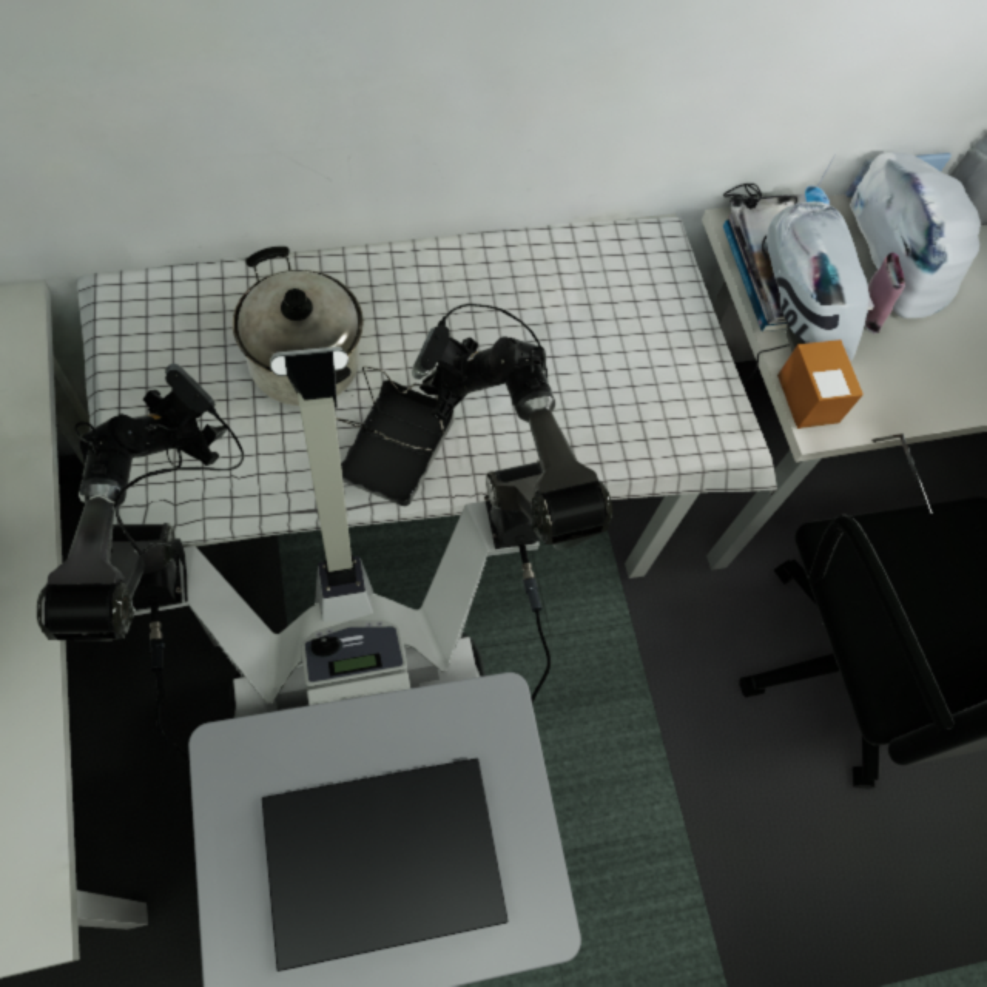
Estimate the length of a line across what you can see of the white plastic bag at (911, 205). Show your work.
Actual size ~ 32.6 cm
Endpoints: (889, 152), (951, 299)
Size in the image = sqrt((951 - 889)**2 + (299 - 152)**2) = 160 px
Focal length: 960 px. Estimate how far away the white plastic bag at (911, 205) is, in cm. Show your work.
Distance = focal length * actual size / size in the image = 960 * 32.6 / 160 = 195.6 cm
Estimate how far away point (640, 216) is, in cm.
202.7
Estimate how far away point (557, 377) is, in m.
1.829
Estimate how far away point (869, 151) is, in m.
1.995
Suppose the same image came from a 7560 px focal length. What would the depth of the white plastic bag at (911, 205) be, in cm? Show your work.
Distance = focal length * actual size / size in the image = 7560 * 32.6 / 160 = 1540.3 cm
